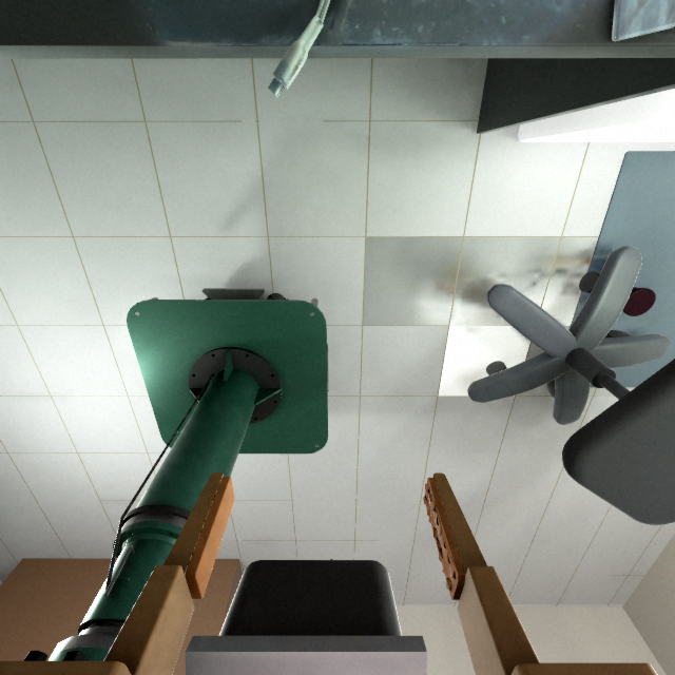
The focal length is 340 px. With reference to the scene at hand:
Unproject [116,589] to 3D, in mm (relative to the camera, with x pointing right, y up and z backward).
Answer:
(-286, -326, -436)

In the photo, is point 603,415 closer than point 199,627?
Yes

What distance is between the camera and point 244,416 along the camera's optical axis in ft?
2.567

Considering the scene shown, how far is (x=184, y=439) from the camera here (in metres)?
0.662

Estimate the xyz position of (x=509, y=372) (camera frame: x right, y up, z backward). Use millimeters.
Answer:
(541, -111, -1057)

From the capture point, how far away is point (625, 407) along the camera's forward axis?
2.248 ft

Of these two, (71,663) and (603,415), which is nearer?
(71,663)

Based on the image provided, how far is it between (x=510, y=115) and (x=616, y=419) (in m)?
0.661

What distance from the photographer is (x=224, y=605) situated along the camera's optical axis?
4.974 ft

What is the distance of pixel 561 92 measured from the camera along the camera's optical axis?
53.7 cm

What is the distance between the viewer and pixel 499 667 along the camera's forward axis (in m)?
0.074

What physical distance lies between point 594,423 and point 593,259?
551 mm

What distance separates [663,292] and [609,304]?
0.300 metres

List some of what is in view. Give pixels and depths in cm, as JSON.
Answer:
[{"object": "white usb cable", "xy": [295, 64], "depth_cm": 17.8}]

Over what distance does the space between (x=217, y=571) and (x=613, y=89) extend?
6.961ft

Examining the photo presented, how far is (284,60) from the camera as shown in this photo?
0.581ft

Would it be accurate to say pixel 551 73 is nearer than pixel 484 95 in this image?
Yes

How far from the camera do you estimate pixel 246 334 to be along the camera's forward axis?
0.853 metres
